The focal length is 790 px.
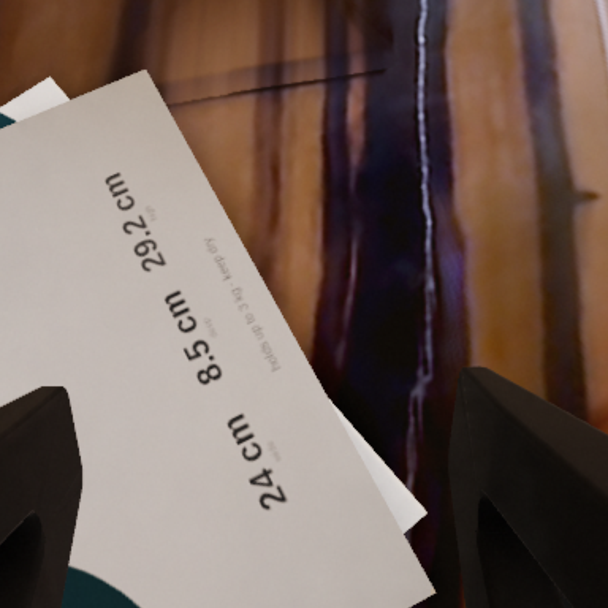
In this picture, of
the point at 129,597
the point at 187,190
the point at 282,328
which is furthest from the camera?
the point at 187,190

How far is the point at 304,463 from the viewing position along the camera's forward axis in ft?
0.908

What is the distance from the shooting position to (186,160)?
32.4cm

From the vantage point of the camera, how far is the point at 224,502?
0.271m

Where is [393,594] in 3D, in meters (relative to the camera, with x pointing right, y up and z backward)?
(0.030, -0.097, -0.260)

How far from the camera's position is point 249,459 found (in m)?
0.277

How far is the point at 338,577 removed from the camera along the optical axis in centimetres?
26.2

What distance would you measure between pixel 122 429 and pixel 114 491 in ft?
0.073

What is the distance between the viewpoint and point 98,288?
30.2 cm

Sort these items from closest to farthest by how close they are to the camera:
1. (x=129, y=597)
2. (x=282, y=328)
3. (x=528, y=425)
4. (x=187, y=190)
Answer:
1. (x=528, y=425)
2. (x=129, y=597)
3. (x=282, y=328)
4. (x=187, y=190)

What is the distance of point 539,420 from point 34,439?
4.8cm

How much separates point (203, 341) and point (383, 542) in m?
0.098

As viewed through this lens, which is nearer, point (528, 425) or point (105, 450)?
point (528, 425)

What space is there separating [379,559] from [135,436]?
3.78 inches

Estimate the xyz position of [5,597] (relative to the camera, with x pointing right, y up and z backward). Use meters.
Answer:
(-0.029, -0.029, -0.076)

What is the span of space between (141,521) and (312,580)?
62 millimetres

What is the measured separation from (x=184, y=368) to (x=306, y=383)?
4.5 centimetres

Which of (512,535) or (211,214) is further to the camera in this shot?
(211,214)

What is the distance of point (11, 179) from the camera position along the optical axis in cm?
32.0

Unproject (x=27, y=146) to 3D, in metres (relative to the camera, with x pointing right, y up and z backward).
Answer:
(-0.113, 0.065, -0.326)

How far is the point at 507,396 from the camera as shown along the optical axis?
0.072 meters

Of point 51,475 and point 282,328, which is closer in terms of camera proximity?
point 51,475

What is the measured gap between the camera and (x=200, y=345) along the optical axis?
0.963 feet
